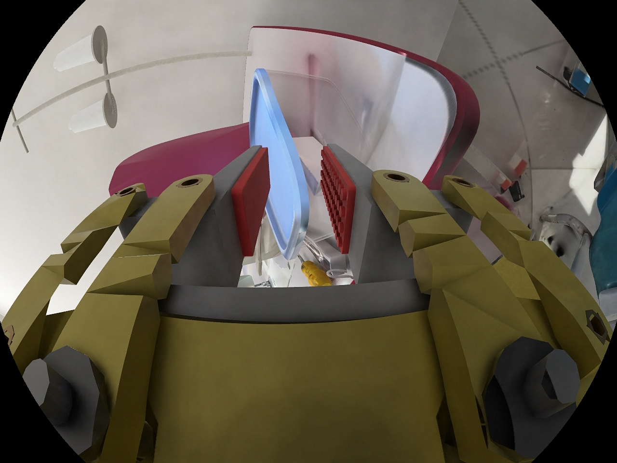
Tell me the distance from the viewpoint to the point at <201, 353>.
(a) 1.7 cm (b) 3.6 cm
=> (a) 1.7 cm
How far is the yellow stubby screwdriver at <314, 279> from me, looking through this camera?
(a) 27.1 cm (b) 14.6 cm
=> (a) 27.1 cm
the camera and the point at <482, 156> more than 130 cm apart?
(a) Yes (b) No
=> (b) No
